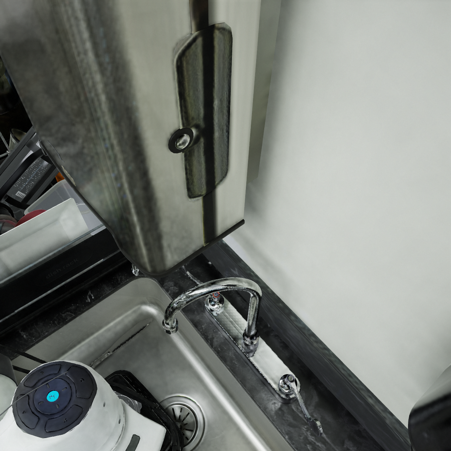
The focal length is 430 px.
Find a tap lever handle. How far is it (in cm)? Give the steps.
Position in the image: (313, 425)
Edge pixels: (287, 375), (320, 435)
Size in pixels = √((320 - 287)² + (435 - 375)²) = 68 px
Physical size ≈ 11.1 cm
Distance from the camera = focal length · physical size / size in pixels = 430 · 11.1 / 68 = 70.2 cm
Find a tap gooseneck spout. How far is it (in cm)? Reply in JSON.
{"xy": [170, 328], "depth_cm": 62.9}
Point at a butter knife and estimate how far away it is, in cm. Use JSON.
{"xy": [125, 340], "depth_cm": 98.2}
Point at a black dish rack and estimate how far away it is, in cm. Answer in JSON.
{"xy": [73, 264], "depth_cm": 80.8}
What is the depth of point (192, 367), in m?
0.951
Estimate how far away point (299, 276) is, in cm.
67.6
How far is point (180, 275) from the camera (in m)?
0.922
